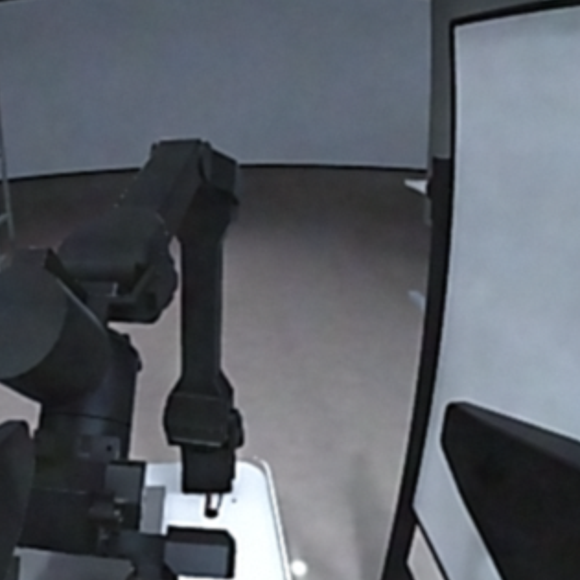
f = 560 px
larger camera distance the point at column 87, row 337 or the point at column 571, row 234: point at column 571, row 234
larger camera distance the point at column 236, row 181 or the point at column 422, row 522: point at column 422, row 522
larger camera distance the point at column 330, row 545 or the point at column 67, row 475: point at column 330, row 545
